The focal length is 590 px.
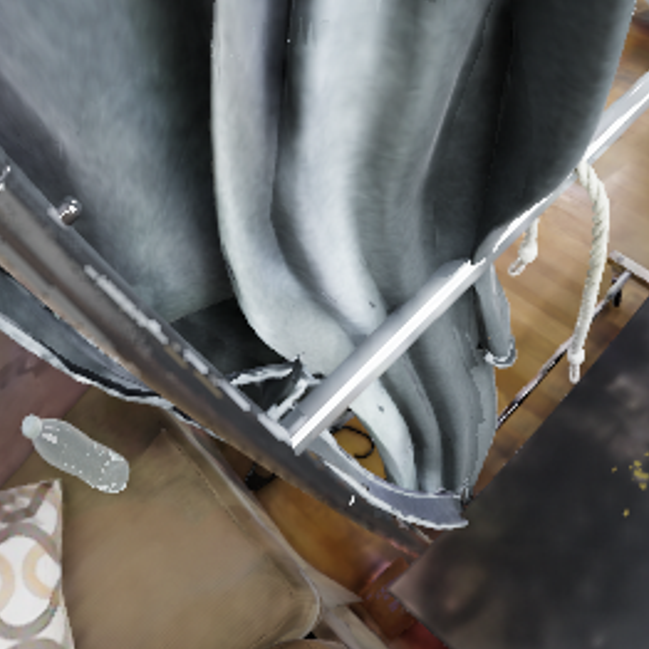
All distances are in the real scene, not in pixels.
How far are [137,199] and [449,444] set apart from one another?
0.45 metres

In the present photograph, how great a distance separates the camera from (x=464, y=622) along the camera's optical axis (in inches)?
24.10

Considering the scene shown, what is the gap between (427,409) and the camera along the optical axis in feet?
1.68

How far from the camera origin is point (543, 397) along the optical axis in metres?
1.16

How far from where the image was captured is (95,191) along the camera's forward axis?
0.20 m

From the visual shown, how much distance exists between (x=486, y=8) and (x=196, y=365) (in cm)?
17.9

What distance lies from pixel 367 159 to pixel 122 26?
0.11 meters

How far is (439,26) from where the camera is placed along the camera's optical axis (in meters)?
0.16

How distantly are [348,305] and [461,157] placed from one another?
0.10 m

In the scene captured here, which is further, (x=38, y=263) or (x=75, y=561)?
(x=75, y=561)

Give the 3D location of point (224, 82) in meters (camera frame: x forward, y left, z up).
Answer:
(0.170, 0.033, 0.072)

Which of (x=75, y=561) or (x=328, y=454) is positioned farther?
(x=75, y=561)

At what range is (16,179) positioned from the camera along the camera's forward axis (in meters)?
0.15

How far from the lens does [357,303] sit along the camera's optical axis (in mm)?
324

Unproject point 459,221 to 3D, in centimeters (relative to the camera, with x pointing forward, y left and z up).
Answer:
(31.9, -7.4, 5.7)

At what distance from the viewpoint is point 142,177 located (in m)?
0.22
